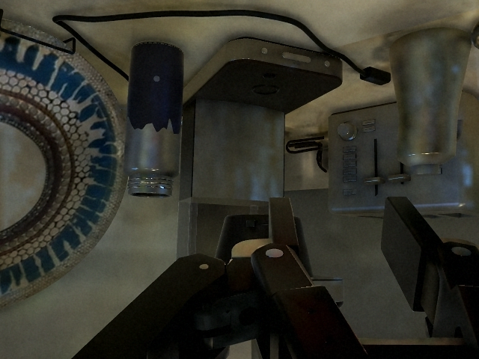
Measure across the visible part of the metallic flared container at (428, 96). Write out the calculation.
Actual size ~ 17.6 cm
Opposite edges: (429, 27), (429, 175)
Apparent size = 175 - 27 = 148 px
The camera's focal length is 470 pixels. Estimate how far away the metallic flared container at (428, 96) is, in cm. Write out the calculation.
Depth = focal length * actual size / apparent size = 470 * 17.6 / 148 = 55.9 cm
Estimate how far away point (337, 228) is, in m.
1.191
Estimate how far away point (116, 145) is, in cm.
73.5
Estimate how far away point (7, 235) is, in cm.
68.5
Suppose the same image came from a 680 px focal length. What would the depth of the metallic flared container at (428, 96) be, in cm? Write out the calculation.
Depth = focal length * actual size / apparent size = 680 * 17.6 / 148 = 80.9 cm
